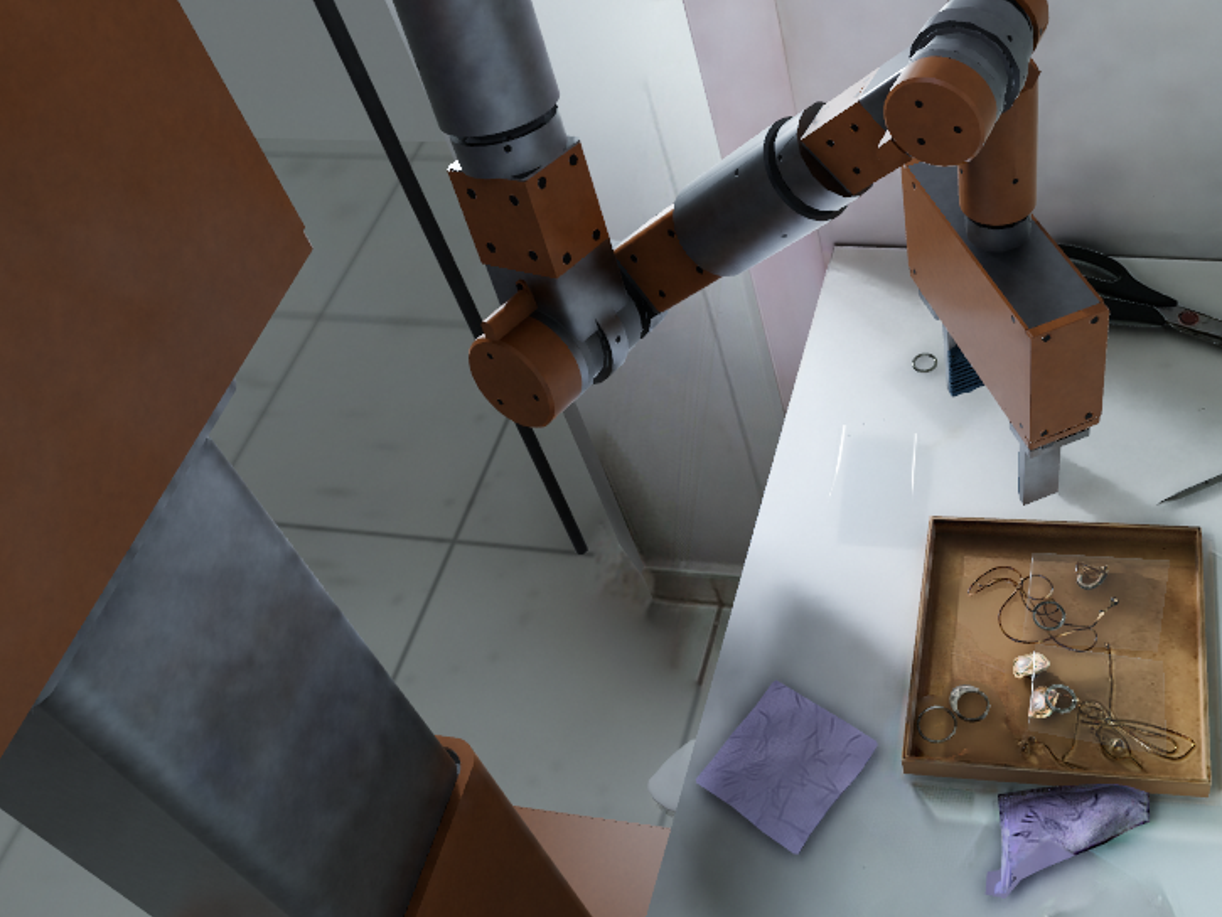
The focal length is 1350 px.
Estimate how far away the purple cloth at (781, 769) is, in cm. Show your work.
Real size ≈ 7.6 cm
Edge pixels: (746, 817), (827, 709)
Apparent size = sqrt((827 - 746)^2 + (817 - 709)^2) = 135 px
Depth = focal length * real size / apparent size = 1350 * 7.6 / 135 = 76.0 cm
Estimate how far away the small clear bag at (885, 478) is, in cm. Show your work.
Real size ≈ 5.5 cm
Edge pixels: (832, 473), (916, 482)
Apparent size = sqrt((916 - 832)^2 + (482 - 473)^2) = 84 px
Depth = focal length * real size / apparent size = 1350 * 5.5 / 84 = 88.4 cm
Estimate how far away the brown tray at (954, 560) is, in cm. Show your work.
Real size ≈ 16.6 cm
Edge pixels: (913, 648), (1206, 662)
Apparent size = sqrt((1206 - 913)^2 + (662 - 648)^2) = 293 px
Depth = focal length * real size / apparent size = 1350 * 16.6 / 293 = 76.5 cm
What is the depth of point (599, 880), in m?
1.371
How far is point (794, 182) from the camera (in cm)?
66.2
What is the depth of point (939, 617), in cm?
80.3
